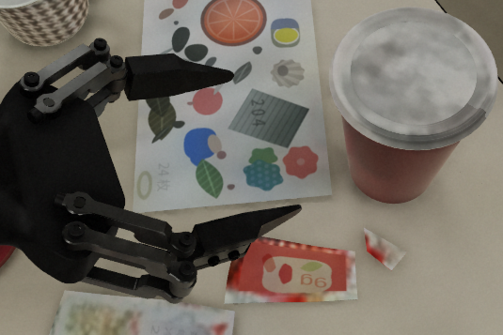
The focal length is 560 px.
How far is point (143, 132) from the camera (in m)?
0.44
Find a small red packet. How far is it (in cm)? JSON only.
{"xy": [319, 277], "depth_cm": 37.8}
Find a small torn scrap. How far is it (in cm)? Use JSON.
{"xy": [377, 250], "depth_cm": 38.4}
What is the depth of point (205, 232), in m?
0.24
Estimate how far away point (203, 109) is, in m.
0.45
